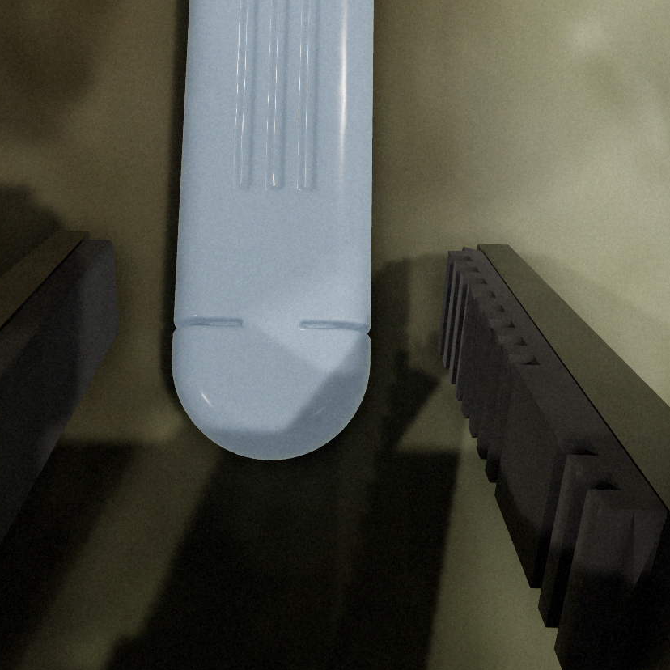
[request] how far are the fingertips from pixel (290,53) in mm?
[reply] The Euclidean distance from the gripper fingertips to pixel (290,53) is 30 millimeters.
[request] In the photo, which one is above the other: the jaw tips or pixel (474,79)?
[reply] In the photo, pixel (474,79) is above the jaw tips.
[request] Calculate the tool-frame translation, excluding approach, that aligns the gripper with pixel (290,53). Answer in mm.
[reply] The sideways and vertical offset from the gripper's axis to pixel (290,53) is 1 millimeter right and 25 millimeters up.
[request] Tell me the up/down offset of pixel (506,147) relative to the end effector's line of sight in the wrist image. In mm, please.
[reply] Measured in the wrist cam image, pixel (506,147)'s vertical distance from the end effector's aim line is 13 millimeters up.
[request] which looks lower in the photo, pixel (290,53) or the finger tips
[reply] In the photo, the finger tips appear lower than pixel (290,53).
